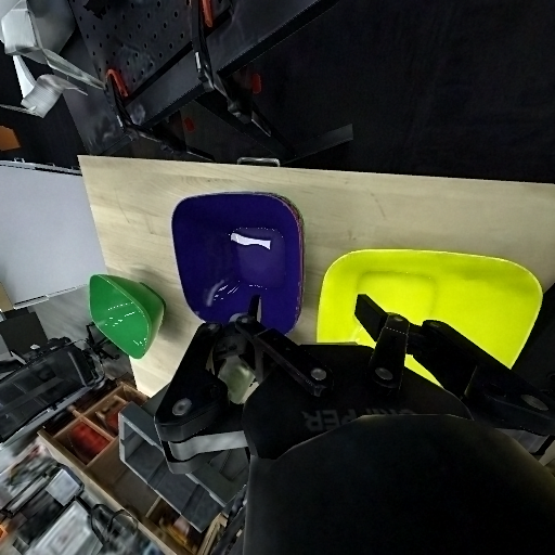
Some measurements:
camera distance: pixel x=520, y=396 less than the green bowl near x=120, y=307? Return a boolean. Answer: true
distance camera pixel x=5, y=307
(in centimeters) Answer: roughly 106.0 centimetres
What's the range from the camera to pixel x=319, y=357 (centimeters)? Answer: roughly 8.7 centimetres
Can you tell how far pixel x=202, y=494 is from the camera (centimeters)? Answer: roughly 51.2 centimetres
